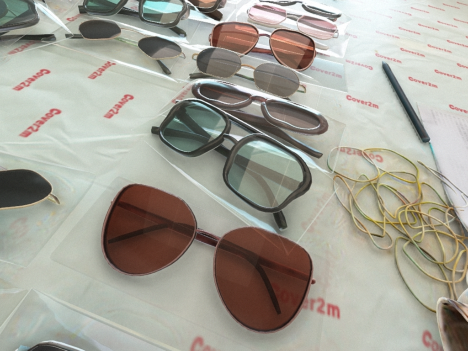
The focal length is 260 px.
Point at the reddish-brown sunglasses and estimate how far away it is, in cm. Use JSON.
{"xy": [272, 274], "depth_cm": 15.2}
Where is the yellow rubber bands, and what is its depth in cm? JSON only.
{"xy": [360, 210], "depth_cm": 21.6}
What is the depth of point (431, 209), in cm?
22.8
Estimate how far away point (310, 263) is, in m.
0.155
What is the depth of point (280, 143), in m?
0.196
